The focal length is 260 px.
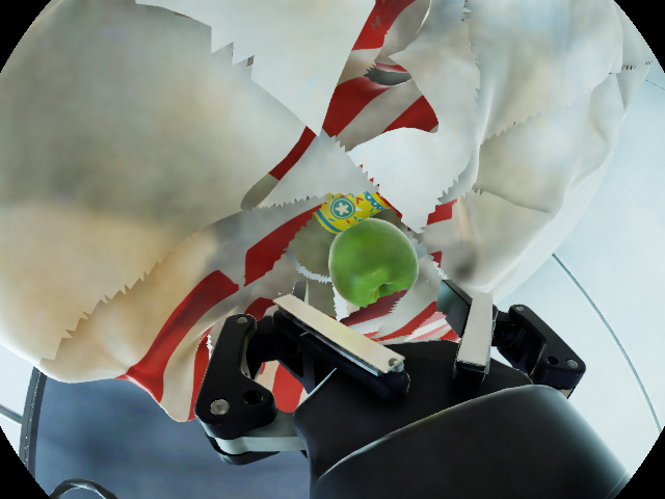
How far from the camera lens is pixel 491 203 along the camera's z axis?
13.8 cm

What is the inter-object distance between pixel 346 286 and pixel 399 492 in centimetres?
17.3

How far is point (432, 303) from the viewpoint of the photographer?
267 millimetres

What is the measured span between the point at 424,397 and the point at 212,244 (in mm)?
112

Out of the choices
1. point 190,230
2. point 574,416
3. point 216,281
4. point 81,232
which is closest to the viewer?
point 574,416

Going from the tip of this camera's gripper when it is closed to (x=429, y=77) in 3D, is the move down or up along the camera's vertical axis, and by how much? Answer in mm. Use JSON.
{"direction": "up", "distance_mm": 70}

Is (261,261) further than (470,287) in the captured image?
No

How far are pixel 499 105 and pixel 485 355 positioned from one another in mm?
95

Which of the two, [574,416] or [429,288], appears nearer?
[574,416]

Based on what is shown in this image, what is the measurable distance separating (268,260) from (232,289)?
0.03 meters

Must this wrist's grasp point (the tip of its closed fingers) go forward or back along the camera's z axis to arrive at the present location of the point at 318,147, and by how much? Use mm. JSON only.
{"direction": "back", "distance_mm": 66}

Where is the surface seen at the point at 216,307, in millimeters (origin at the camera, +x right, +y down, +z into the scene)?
(-70, 35, 144)

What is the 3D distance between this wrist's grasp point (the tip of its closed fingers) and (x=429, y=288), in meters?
0.13

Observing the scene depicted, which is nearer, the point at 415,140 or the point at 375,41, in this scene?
the point at 415,140

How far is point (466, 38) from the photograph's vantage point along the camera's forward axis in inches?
2.06

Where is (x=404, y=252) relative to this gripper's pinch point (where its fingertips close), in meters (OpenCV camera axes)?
(0.028, -0.022, 0.023)

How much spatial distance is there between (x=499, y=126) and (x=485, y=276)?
0.11 metres

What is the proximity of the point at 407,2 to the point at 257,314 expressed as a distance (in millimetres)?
267

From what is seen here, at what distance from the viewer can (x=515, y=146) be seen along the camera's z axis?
0.346ft

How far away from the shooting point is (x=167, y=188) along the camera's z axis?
69 millimetres

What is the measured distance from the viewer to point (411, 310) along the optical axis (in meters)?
0.28

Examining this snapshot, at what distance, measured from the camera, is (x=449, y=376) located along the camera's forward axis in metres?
0.07

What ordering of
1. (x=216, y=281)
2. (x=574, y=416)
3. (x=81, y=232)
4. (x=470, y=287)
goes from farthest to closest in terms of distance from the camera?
(x=470, y=287) → (x=216, y=281) → (x=81, y=232) → (x=574, y=416)

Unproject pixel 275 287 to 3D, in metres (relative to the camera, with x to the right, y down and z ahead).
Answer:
(-0.053, 0.035, 0.235)

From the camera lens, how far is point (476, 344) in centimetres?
7.3

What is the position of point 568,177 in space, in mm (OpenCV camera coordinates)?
(148, -45, 110)

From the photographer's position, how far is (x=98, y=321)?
0.07 metres
